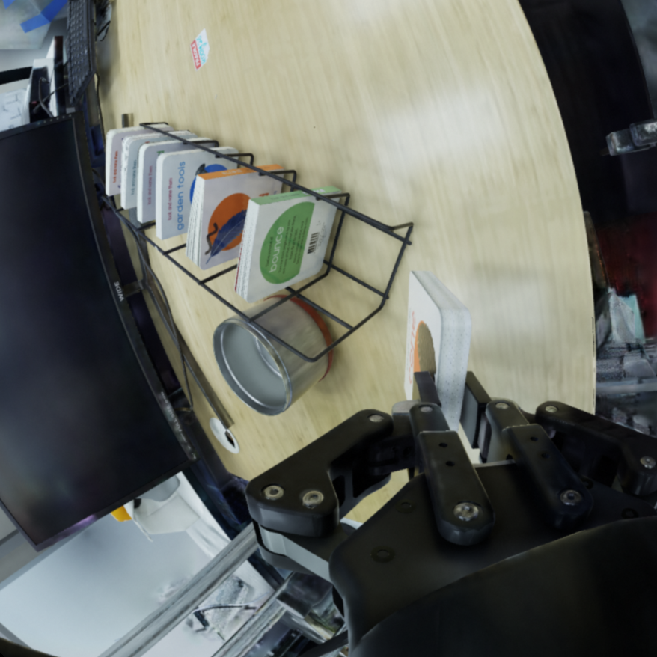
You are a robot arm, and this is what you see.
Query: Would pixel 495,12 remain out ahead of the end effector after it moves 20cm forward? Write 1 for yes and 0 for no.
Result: 0
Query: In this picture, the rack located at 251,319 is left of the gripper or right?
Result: left
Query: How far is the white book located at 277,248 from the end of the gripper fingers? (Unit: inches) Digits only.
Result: 7.0
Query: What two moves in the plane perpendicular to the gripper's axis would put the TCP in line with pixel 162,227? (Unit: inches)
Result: left: 9.9, up: 3.5
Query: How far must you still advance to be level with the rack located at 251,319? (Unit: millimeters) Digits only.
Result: 110
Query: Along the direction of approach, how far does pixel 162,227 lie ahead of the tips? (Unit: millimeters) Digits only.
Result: 162
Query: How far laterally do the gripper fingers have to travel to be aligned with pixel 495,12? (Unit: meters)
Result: right: 0.058
